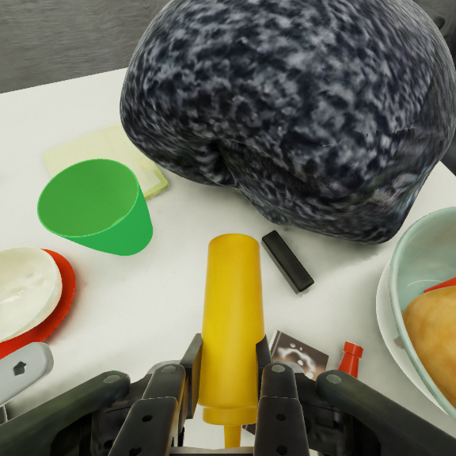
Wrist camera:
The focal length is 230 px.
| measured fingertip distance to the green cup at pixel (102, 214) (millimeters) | 204 |
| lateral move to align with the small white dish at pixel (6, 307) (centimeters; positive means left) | 21.1 |
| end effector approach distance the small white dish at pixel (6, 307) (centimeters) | 8.2 |
